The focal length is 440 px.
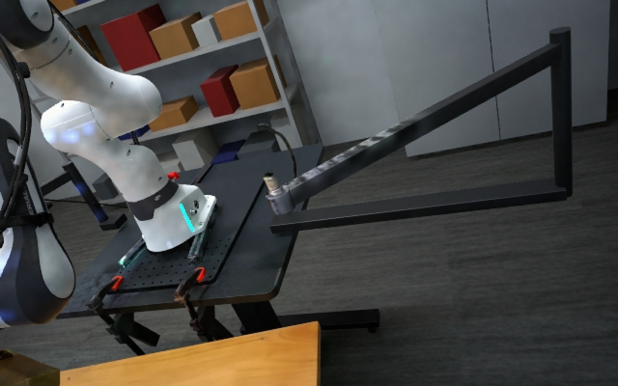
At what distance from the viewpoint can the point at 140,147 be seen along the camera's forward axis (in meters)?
1.014

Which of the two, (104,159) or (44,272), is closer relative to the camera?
(44,272)

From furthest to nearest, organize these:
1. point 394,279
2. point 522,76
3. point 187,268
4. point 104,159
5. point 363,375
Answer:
point 394,279 → point 363,375 → point 187,268 → point 104,159 → point 522,76

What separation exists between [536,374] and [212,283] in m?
1.122

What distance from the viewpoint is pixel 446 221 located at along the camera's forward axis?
7.252ft

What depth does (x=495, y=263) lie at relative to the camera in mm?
1877

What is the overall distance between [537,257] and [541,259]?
0.018 m

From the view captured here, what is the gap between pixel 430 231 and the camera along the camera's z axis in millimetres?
2186

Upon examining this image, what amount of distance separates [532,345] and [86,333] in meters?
2.111

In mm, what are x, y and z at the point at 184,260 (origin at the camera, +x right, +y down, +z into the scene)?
(-295, 159, 1051)

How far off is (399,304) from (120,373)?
1.209 metres

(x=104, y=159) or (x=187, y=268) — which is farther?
(x=187, y=268)

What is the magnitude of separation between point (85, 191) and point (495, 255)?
63.49 inches

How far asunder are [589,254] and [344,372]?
42.63 inches

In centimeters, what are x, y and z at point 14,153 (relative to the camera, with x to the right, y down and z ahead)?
(-36.2, -4.8, 54.5)

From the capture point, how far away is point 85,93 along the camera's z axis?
84.1cm

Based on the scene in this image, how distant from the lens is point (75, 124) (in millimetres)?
908

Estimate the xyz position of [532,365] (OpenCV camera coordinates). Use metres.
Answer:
(0.736, 0.567, 1.458)

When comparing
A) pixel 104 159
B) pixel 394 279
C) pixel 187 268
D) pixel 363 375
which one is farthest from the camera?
pixel 394 279

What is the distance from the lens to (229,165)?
147.7cm

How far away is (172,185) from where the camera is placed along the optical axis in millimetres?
1059

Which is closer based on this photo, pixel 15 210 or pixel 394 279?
pixel 15 210

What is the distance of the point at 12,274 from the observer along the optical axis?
49.4cm
